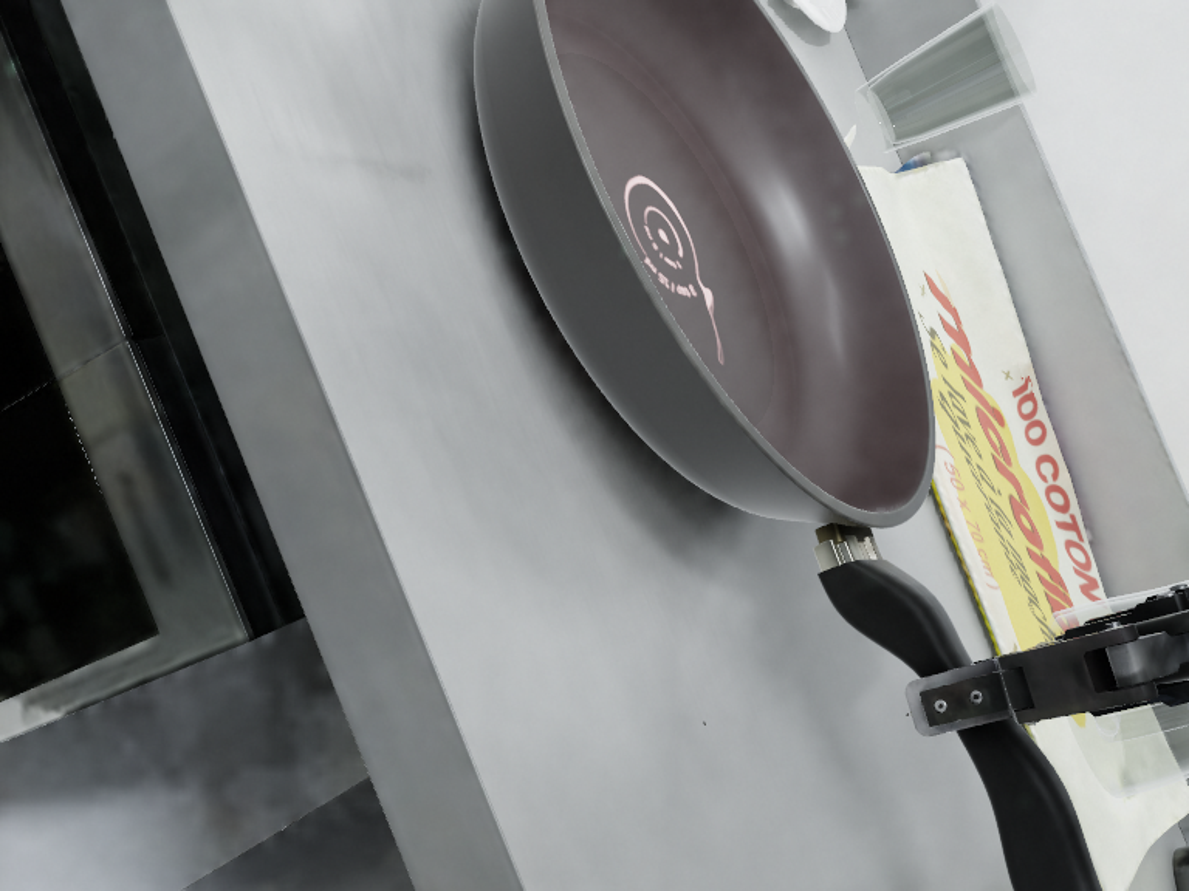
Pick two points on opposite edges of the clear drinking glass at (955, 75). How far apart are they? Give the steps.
Actual size ≈ 13.2 cm
Edges: (861, 119), (1021, 45)
Size in the image = √((1021 - 861)² + (119 - 45)²) = 176 px
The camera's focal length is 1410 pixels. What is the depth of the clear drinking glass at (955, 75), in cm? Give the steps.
Depth = focal length · actual size / size in the image = 1410 · 13.2 / 176 = 105.8 cm
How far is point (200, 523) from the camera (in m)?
0.505
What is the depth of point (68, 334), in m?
0.519
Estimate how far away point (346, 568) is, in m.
0.419
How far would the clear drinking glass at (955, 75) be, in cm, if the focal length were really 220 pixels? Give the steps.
Depth = focal length · actual size / size in the image = 220 · 13.2 / 176 = 16.5 cm
